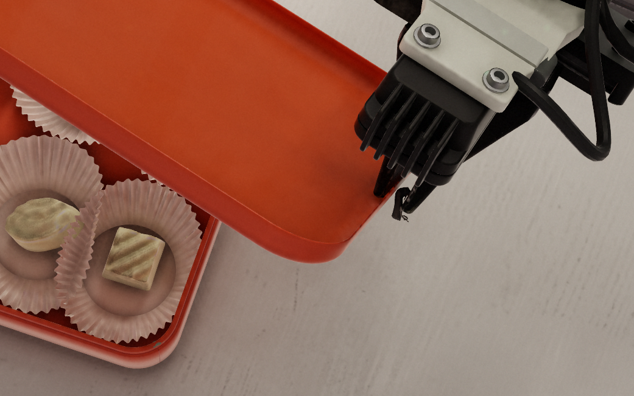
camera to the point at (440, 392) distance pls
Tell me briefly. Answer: Looks like 70.4 cm.
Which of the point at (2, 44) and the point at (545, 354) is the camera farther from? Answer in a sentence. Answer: The point at (545, 354) sits farther back.
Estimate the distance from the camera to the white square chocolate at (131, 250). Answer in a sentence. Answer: It's roughly 68.7 cm from the lens.
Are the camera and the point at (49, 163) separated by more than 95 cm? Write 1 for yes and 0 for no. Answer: 0
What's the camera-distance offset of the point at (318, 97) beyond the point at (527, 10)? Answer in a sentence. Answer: The point at (318, 97) is farther by 15.2 cm.
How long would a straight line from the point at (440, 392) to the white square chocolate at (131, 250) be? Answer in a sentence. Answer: That's roughly 17.2 cm.
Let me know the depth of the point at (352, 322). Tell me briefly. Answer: Around 70.8 cm.
